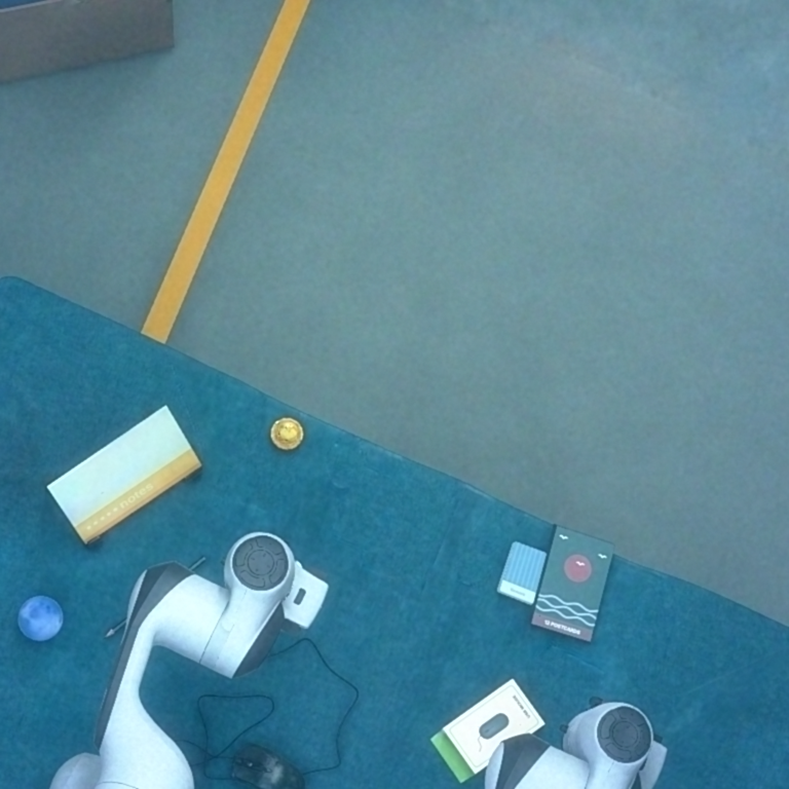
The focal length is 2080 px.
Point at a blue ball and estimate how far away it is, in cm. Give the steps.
Pixel: (39, 618)
Edge pixels: (40, 595), (40, 640)
Size in the image = 640 - 595 = 45 px
Physical size: about 6.6 cm
Distance = focal length * physical size / size in the image = 2080 * 6.6 / 45 = 305.1 cm
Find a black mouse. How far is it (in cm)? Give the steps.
Pixel: (275, 768)
Edge pixels: (233, 757), (304, 785)
Size in the image = sqrt((304 - 233)^2 + (785 - 757)^2) = 76 px
Physical size: about 11.4 cm
Distance = focal length * physical size / size in the image = 2080 * 11.4 / 76 = 312.0 cm
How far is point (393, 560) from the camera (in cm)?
318.5
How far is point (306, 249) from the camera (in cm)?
405.6
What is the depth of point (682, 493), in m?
4.014
